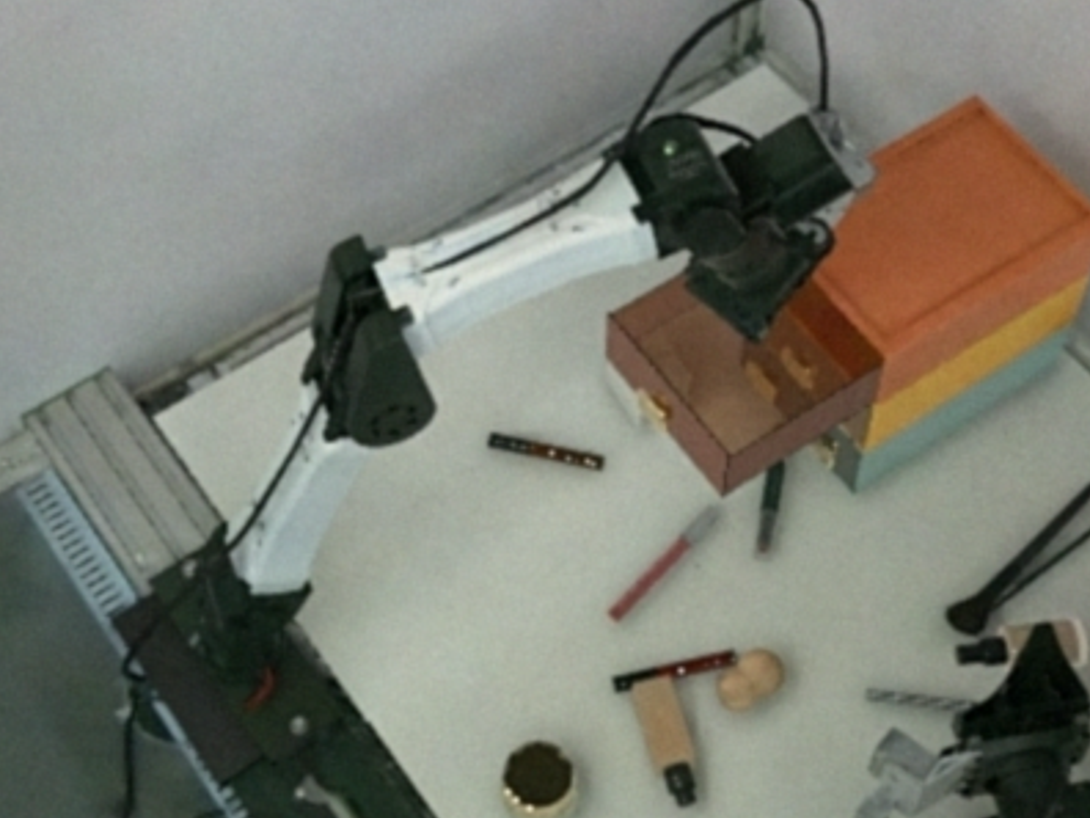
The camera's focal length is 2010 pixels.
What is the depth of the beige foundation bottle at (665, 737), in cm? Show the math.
Physical size ≈ 8.9 cm
Endpoints: (647, 680), (682, 787)
Apparent size = √((682 - 647)² + (787 - 680)²) = 113 px
Distance = focal length · physical size / apparent size = 2010 · 8.9 / 113 = 158.3 cm
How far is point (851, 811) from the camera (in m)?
1.577
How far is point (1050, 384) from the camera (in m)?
1.795
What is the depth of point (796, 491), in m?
1.740
